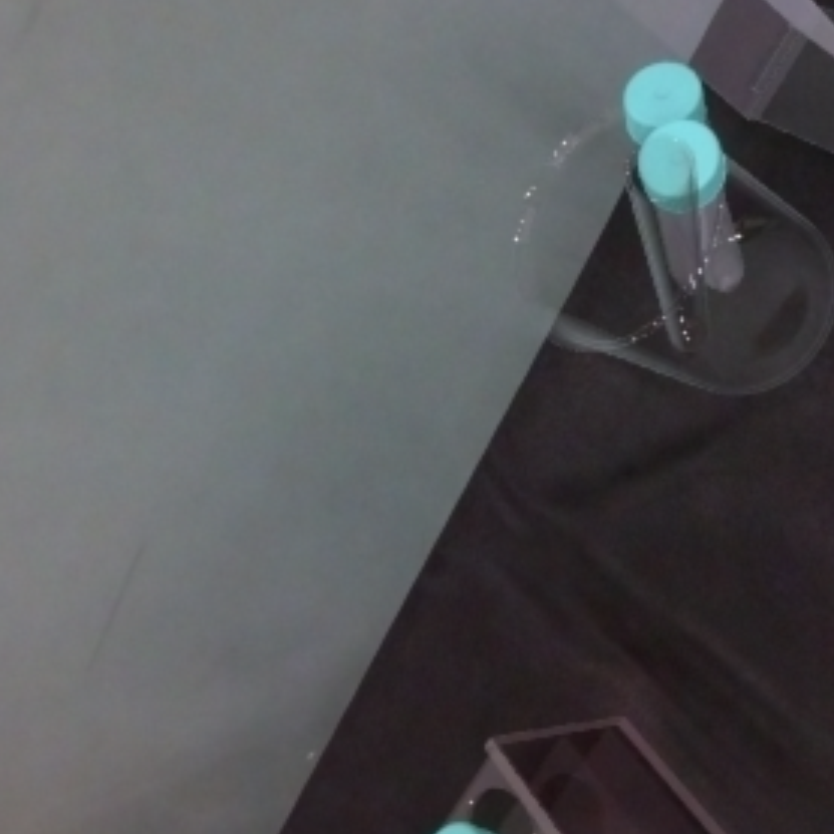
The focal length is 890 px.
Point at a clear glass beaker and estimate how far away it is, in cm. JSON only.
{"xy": [784, 320], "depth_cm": 28.4}
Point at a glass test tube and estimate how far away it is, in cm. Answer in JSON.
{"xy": [669, 176], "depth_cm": 21.0}
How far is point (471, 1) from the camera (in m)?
0.61
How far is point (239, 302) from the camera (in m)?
0.61
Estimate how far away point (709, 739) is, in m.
0.32
